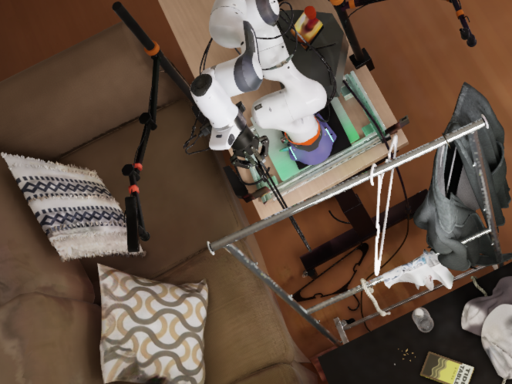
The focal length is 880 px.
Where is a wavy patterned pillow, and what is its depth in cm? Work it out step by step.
Pixel: (137, 348)
Edges: (101, 330), (203, 334)
Size in pixels = sqrt((203 - 101)^2 + (334 - 330)^2) = 102 px
Physical size: about 37.5 cm
Distance from the camera = focal length * physical size / size in pixels = 880 * 37.5 / 102 = 323.5 cm
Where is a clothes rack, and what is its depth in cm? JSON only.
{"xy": [322, 195], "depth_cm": 221.5}
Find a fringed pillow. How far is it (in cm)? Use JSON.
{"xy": [56, 194], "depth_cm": 341.9}
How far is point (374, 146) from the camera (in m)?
3.246
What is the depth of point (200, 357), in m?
3.353
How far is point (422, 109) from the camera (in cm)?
406.5
